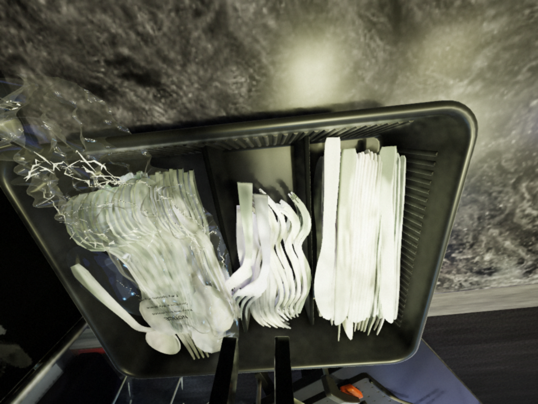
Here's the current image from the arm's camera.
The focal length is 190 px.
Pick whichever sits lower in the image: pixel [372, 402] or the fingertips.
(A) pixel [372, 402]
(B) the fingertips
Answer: (A)
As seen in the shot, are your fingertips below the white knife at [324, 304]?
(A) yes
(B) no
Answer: (A)
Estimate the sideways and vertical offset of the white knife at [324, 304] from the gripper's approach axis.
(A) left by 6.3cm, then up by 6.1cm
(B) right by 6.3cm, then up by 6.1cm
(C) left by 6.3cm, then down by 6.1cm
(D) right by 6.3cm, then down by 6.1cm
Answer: (D)
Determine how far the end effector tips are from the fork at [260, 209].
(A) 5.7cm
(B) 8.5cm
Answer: (B)
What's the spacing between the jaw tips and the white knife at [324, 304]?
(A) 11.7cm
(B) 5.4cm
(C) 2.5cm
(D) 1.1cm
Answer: (A)
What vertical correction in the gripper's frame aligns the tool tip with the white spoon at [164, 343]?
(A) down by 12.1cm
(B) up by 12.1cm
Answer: (A)
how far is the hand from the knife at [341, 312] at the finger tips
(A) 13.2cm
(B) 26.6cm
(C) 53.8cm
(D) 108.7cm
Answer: (A)
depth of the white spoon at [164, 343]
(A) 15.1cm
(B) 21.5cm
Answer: (B)
